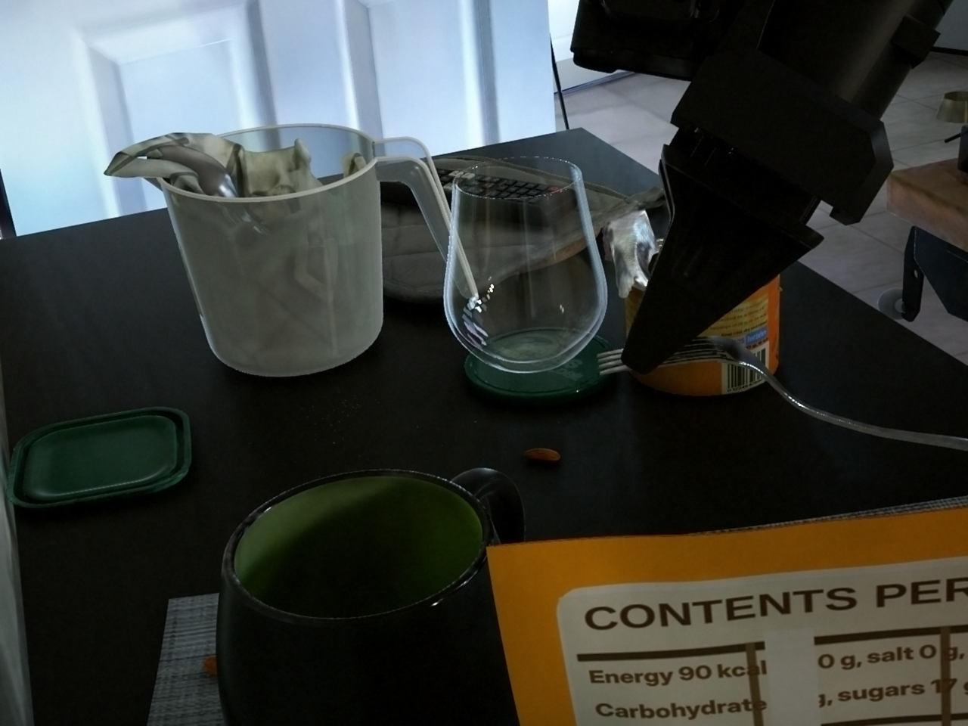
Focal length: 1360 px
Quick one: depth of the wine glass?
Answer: I'd estimate 71.2 cm.
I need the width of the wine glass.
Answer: 8.4 cm
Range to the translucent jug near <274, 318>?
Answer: Maybe 75.9 cm.
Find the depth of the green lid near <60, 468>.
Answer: Somewhere near 71.5 cm.
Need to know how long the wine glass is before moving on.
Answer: I'd guess 12.2 cm.
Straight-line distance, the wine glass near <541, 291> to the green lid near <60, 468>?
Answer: Just about 27.0 cm.
